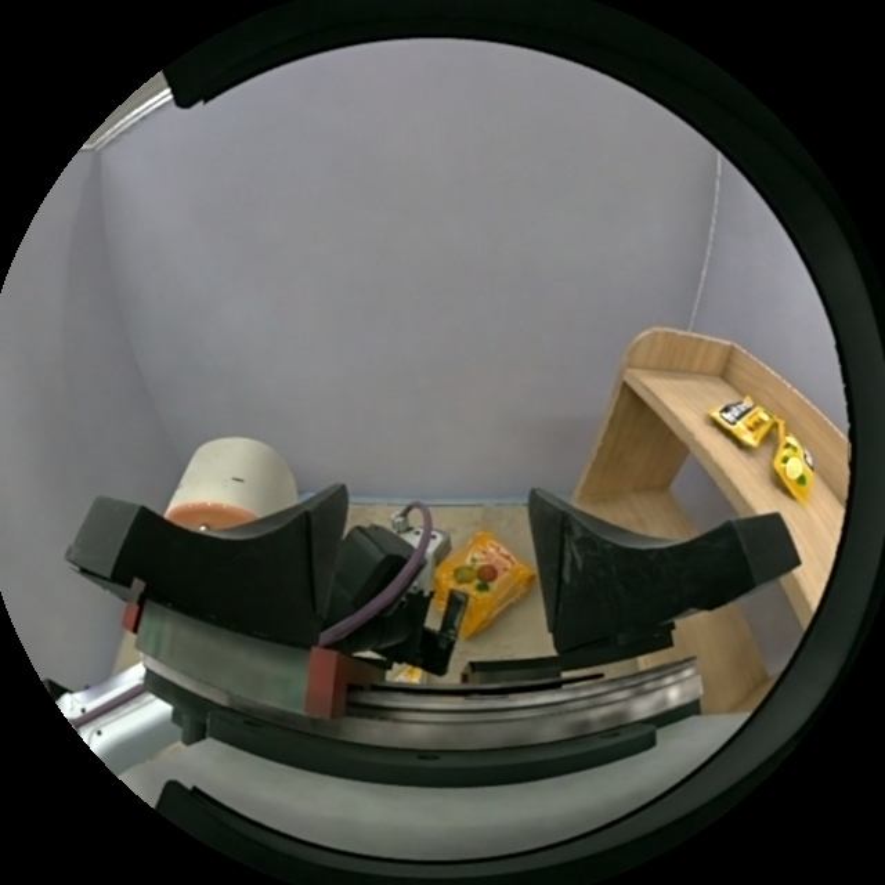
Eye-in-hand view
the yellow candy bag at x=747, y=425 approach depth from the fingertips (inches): 3
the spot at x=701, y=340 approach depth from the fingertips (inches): 8
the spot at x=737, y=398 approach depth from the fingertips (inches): 6
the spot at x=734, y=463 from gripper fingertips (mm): 247
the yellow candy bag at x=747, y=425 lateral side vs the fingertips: right
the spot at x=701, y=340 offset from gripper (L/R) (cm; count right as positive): +31
